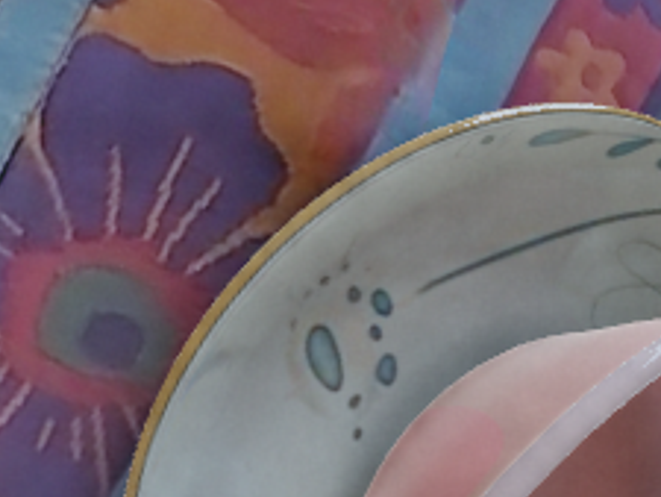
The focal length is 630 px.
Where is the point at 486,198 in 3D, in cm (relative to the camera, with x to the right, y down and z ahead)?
(3.4, -1.1, 13.7)

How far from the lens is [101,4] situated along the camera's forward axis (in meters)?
0.124

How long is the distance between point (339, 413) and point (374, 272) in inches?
1.33

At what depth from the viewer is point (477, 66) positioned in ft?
0.456

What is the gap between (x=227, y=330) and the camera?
0.361ft

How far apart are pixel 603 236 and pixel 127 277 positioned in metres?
0.116

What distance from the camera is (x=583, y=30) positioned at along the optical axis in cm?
15.1

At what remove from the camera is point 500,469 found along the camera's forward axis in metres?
0.080

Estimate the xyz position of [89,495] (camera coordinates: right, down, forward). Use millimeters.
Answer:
(-56, 57, 132)

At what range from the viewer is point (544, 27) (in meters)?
0.146

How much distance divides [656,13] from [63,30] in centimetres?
15.7

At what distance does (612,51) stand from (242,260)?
0.369ft

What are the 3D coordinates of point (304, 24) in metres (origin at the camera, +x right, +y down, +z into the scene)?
(-0.006, -0.049, 0.133)

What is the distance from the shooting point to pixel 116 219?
13.1 cm

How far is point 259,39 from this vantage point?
132mm

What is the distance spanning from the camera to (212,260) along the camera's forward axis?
0.134 m
